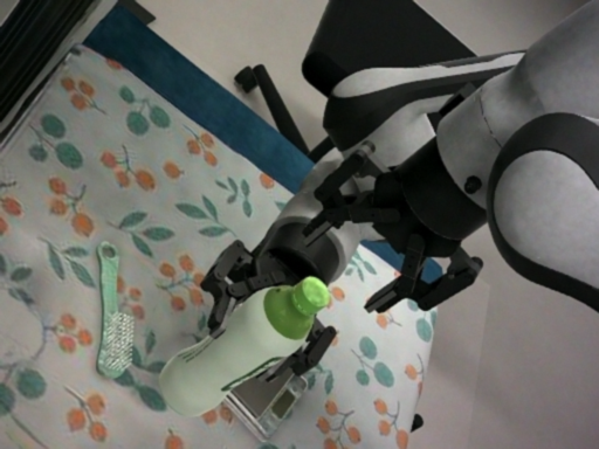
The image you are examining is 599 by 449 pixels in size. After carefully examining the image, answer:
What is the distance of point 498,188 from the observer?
623mm

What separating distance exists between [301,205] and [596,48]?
1.538ft

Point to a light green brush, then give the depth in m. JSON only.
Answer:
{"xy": [114, 356], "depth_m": 1.114}

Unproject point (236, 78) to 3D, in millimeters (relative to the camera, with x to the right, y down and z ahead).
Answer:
(-156, -364, 2678)

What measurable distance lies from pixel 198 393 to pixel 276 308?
0.140 metres

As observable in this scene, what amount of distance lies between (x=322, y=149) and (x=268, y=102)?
23.9cm

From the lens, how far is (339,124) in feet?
3.470

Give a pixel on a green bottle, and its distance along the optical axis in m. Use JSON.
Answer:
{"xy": [266, 337], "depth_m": 0.929}

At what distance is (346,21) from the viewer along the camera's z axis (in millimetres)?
2191

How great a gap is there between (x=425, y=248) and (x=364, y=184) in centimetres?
27.2

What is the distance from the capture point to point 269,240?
1076 millimetres

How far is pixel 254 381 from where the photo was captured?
119.9 cm

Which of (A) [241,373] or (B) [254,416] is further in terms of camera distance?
(B) [254,416]

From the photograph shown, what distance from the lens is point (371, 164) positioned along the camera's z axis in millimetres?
822

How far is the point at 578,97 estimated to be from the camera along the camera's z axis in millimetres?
683

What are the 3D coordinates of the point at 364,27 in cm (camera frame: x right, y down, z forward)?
(13.5, -40.8, 222.2)

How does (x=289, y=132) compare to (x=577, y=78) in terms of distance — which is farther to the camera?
(x=289, y=132)

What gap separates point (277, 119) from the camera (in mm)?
2567

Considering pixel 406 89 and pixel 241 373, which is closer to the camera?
pixel 241 373
